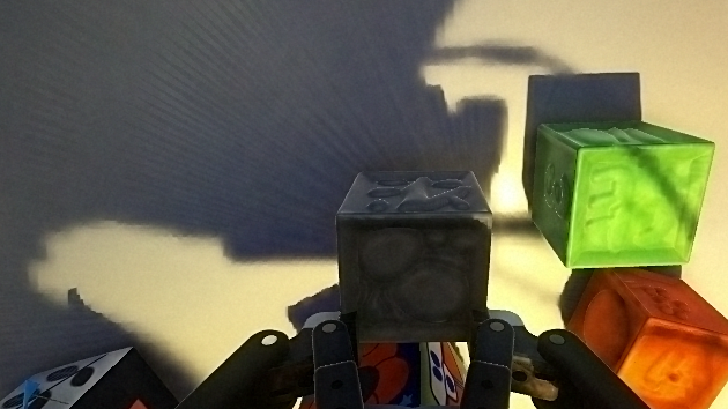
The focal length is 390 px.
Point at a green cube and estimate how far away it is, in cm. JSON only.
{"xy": [654, 183], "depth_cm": 15.7}
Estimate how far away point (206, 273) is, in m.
0.232
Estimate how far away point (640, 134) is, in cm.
17.3
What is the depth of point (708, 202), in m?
0.214
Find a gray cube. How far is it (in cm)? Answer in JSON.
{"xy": [407, 277], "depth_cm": 14.0}
